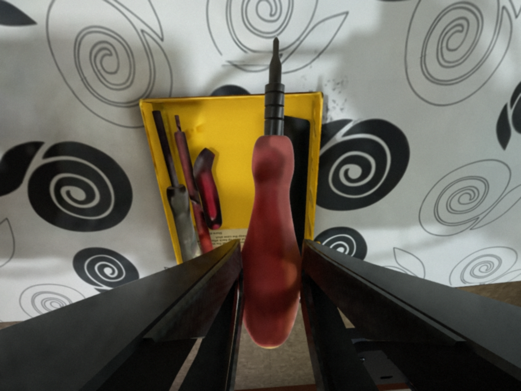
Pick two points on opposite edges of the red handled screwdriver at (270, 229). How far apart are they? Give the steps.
True size ≈ 9.5 cm
Edge pixels: (267, 84), (273, 348)
Size in pixels = √((273 − 267)² + (348 − 84)²) = 264 px
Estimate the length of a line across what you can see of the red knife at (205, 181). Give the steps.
True size ≈ 5.8 cm
Edge pixels: (202, 149), (211, 229)
Size in pixels = √((211 − 202)² + (229 − 149)²) = 81 px
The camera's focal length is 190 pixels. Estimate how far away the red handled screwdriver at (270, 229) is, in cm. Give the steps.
Distance = focal length × true size / size in pixels = 190 × 9.5 / 264 = 6.8 cm
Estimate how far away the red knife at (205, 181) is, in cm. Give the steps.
Distance = focal length × true size / size in pixels = 190 × 5.8 / 81 = 13.6 cm
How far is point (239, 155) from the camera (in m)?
0.131
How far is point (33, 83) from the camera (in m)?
0.113
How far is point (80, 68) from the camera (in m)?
0.111
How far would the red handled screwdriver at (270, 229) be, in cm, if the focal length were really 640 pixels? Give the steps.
Distance = focal length × true size / size in pixels = 640 × 9.5 / 264 = 23.0 cm
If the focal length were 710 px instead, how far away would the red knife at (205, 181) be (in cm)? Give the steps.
Distance = focal length × true size / size in pixels = 710 × 5.8 / 81 = 50.8 cm
